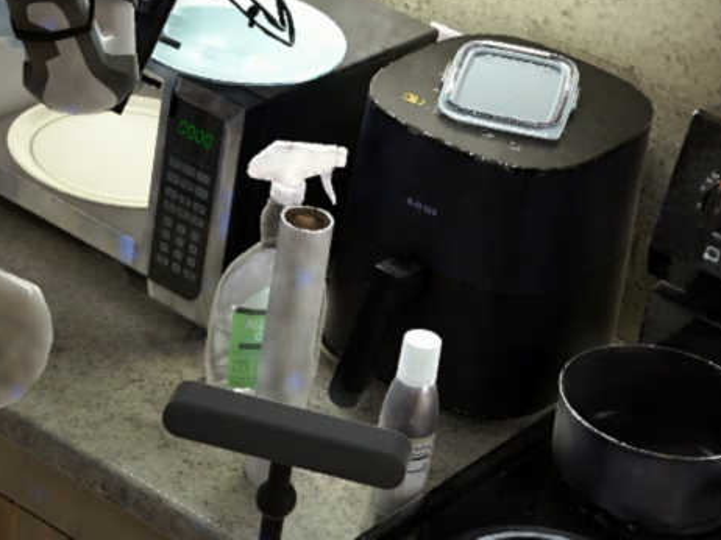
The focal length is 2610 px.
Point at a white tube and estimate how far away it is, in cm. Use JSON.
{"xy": [289, 325], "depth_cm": 238.1}
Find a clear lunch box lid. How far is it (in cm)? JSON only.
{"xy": [483, 61], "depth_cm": 268.2}
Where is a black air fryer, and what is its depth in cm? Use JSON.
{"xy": [468, 205], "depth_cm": 252.0}
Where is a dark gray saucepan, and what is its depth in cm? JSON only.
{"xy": [682, 425], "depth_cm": 252.8}
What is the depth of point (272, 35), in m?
2.383
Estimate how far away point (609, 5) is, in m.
2.707
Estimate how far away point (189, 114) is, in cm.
258.7
